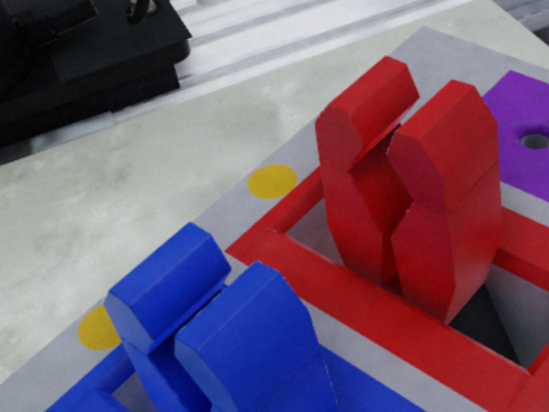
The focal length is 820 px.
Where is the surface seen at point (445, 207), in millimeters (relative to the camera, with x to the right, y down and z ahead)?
(27, 0, 130)

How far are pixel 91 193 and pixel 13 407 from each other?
0.198 meters

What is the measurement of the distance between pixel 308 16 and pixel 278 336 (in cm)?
32.3

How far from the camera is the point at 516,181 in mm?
169

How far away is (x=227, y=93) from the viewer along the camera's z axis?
374 mm

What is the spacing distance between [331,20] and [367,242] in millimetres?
271

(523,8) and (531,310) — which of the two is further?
(523,8)

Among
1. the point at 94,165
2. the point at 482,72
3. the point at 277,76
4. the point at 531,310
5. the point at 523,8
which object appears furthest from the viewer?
the point at 523,8

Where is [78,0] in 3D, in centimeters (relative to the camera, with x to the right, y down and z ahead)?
(-9.5, -9.9, 40.6)

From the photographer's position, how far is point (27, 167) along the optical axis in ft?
1.173

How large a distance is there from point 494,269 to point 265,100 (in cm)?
22.0

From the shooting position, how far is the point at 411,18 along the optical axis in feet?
1.303

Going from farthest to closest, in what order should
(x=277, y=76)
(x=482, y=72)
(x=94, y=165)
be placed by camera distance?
(x=277, y=76) → (x=94, y=165) → (x=482, y=72)

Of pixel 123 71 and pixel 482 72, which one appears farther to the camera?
pixel 123 71

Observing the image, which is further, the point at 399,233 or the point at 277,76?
the point at 277,76

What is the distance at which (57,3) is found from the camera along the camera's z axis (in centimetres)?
40.7

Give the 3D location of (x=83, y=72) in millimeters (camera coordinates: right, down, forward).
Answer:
(-82, -57, 361)

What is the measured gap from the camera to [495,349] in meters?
0.167

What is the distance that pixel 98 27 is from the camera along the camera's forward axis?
0.386 m

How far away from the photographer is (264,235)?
0.555ft

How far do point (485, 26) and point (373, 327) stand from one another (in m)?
0.268

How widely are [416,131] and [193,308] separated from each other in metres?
0.044

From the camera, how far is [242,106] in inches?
14.39
